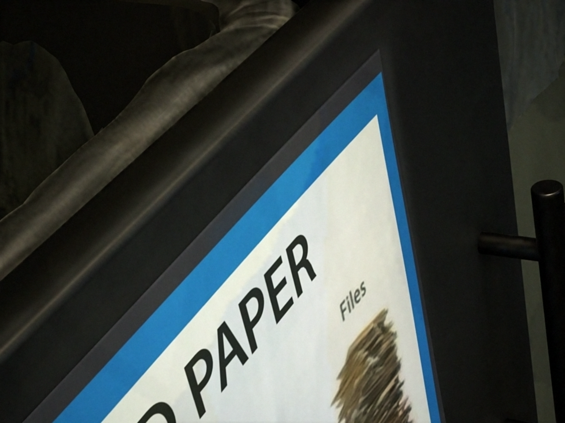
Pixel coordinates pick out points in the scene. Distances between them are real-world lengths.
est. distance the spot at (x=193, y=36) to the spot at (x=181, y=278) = 183mm
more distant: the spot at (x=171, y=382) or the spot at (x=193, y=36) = the spot at (x=193, y=36)
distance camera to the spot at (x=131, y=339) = 319mm
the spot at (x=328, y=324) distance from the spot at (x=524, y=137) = 347mm
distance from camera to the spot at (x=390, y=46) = 426mm
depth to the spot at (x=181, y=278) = 335mm
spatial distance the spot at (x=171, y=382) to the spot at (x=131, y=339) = 23mm
